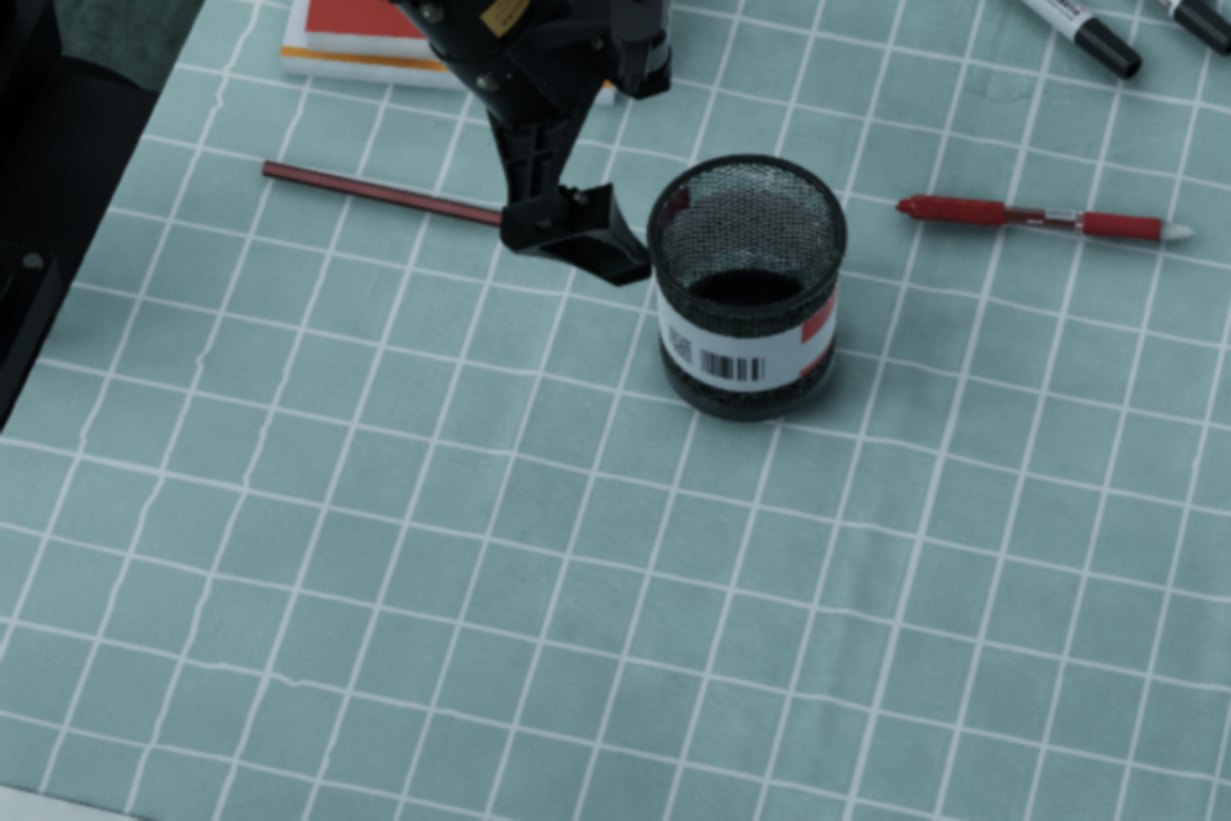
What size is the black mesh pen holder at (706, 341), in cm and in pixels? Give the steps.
Real span: about 12.8 cm
Edges: (747, 153), (747, 421)
Apparent span = 421 - 153 = 268 px
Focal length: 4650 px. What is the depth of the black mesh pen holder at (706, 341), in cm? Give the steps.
Depth = focal length * real span / apparent span = 4650 * 12.8 / 268 = 222.1 cm
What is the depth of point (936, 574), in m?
2.158
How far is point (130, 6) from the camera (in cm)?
333.5
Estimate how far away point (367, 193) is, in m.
2.283
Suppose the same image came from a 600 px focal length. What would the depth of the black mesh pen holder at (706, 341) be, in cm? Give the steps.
Depth = focal length * real span / apparent span = 600 * 12.8 / 268 = 28.7 cm
